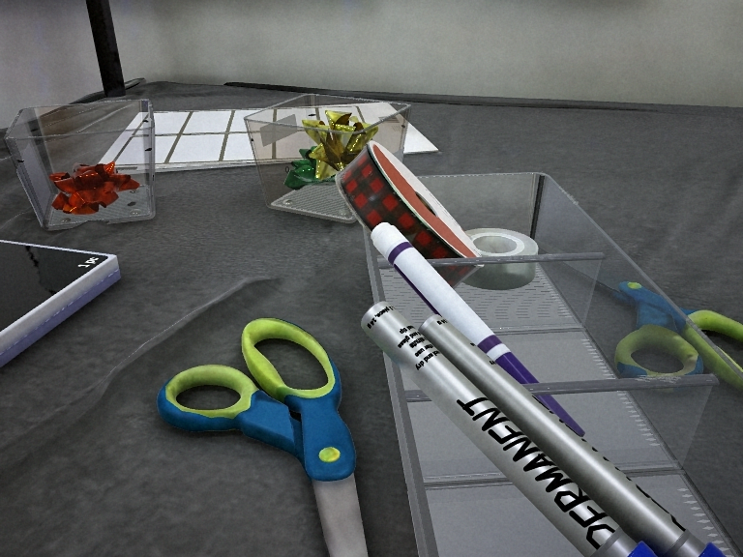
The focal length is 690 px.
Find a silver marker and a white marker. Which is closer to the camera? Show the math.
Silver marker: at (553, 492), depth: about 21.6 cm
White marker: at (387, 238), depth: about 34.1 cm
Comparison: 21.6 < 34.1
Closer to the camera: silver marker
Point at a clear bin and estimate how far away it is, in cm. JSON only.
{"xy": [55, 169], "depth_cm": 48.3}
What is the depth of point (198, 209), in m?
0.55
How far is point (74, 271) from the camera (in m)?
0.41
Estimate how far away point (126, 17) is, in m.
0.98
